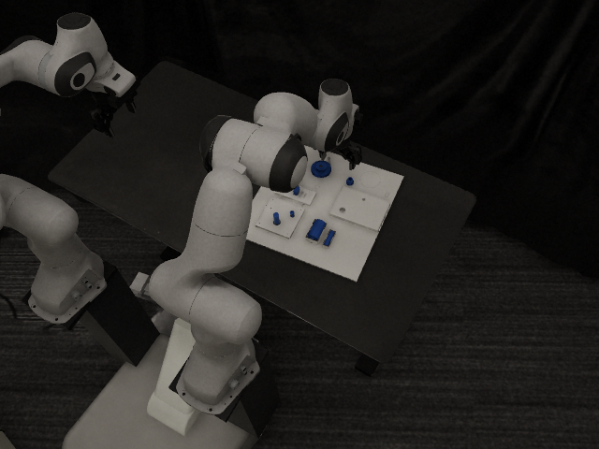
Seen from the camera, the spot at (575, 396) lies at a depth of 2.17 m.
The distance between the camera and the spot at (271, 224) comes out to 1.73 m.
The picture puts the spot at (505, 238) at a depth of 2.53 m.
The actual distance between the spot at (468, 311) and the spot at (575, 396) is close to 0.48 m.
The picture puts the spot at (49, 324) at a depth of 2.42 m.
